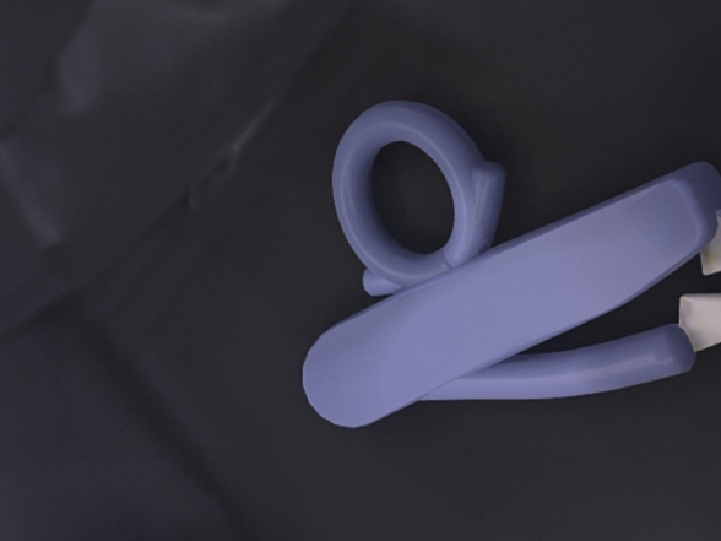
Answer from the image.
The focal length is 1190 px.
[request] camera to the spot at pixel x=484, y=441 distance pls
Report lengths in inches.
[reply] 9.1 inches.
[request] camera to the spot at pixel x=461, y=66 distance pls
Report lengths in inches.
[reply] 8.1 inches.
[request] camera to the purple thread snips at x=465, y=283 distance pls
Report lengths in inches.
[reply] 8.2 inches.
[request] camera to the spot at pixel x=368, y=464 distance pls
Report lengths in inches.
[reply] 10.0 inches.
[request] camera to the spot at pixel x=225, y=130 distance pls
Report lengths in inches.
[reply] 9.9 inches.
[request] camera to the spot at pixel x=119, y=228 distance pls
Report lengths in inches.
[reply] 11.4 inches.
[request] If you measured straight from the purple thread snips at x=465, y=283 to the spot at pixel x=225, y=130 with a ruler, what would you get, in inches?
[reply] 2.8 inches.
